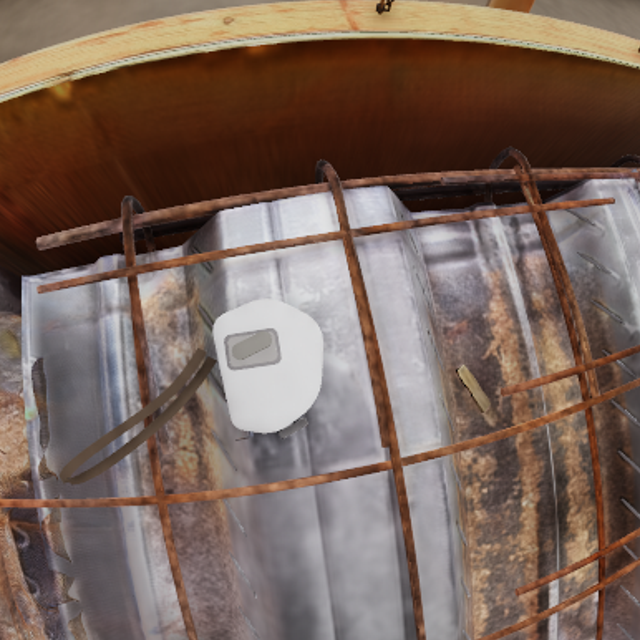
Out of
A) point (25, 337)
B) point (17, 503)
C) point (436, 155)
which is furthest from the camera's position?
point (436, 155)

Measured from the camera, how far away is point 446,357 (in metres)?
0.33

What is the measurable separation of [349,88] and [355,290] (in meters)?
0.15

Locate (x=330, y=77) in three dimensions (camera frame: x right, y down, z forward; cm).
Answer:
(1.1, -16.5, 26.1)

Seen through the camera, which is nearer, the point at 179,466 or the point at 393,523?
the point at 393,523

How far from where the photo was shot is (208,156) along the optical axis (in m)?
0.33

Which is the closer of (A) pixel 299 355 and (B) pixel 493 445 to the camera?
(A) pixel 299 355

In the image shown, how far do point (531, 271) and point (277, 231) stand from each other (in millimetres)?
233

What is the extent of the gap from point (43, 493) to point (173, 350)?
16.6 centimetres

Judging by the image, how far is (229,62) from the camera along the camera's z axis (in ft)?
0.75

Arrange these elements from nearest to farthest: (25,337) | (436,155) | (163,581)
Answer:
(163,581)
(25,337)
(436,155)

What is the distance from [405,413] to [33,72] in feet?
1.09

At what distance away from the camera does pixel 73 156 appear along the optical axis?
0.909ft

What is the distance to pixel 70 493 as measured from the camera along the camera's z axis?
28.1 centimetres

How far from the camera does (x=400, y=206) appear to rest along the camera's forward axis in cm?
32.1

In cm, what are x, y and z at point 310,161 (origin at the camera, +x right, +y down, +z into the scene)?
(-0.6, -14.3, 36.8)

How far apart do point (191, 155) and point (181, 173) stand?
0.092ft

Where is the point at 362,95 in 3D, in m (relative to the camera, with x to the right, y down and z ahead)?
(0.035, -0.165, 0.286)

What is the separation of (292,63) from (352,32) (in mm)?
44

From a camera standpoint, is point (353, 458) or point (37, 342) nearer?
point (353, 458)

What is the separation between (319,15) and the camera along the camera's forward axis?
0.23 metres

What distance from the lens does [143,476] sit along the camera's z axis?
0.941 ft

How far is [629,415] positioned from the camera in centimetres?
30.7
